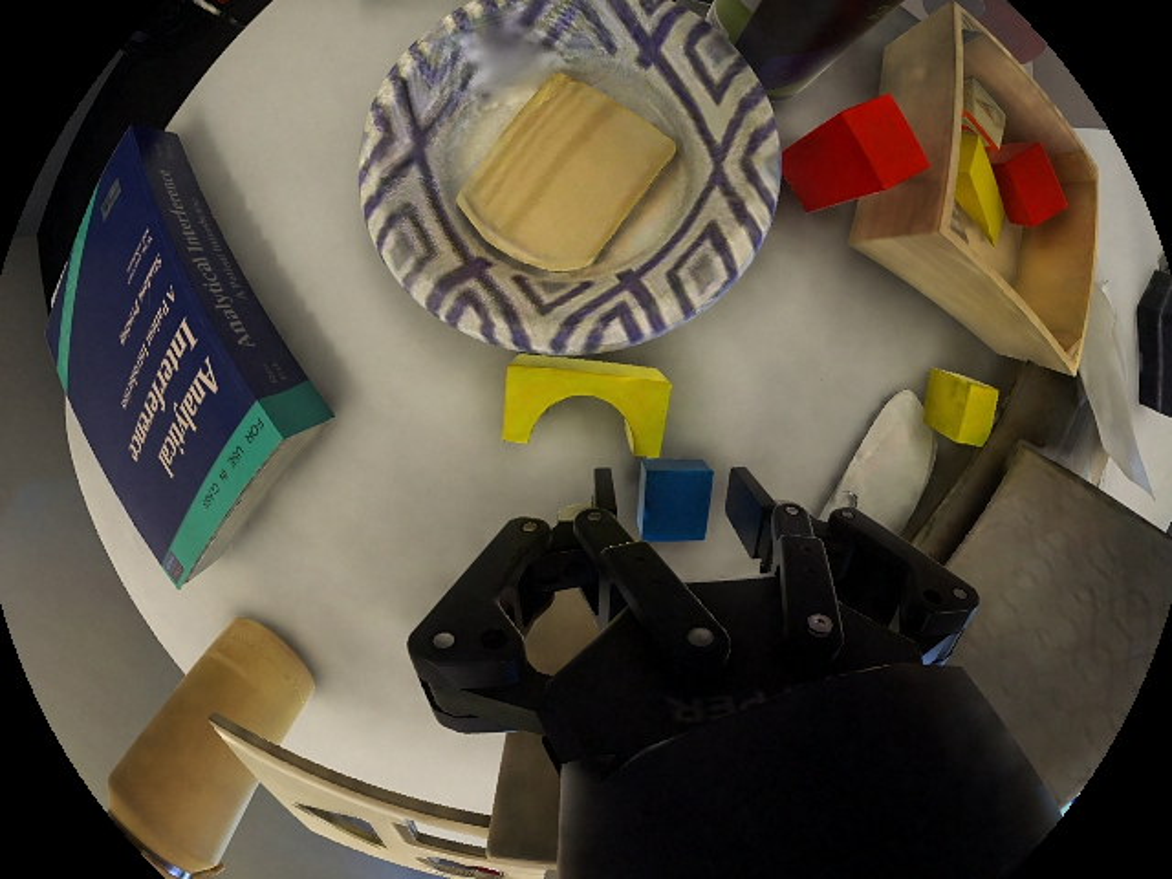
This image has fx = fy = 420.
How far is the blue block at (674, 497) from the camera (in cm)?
18.0
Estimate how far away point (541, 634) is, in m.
0.167
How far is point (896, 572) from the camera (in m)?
0.090
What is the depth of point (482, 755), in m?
0.276
